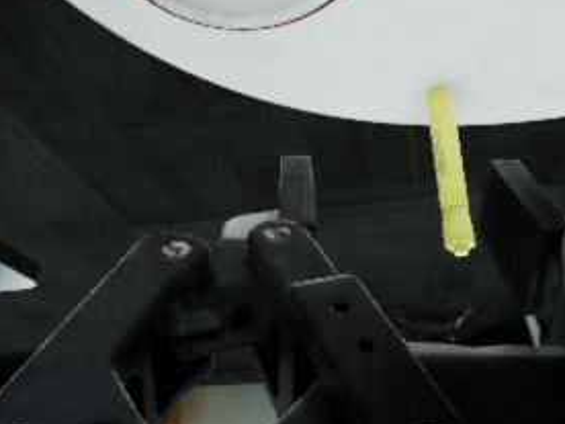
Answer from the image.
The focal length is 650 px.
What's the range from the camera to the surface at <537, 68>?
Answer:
43 cm
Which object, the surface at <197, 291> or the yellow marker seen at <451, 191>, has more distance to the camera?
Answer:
the yellow marker seen at <451, 191>
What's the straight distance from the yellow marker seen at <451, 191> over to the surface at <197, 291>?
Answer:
32 cm
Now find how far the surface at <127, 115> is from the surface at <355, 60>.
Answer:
140 cm
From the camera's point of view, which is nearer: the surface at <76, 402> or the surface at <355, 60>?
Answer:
the surface at <76, 402>
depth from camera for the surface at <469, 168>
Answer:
203 cm
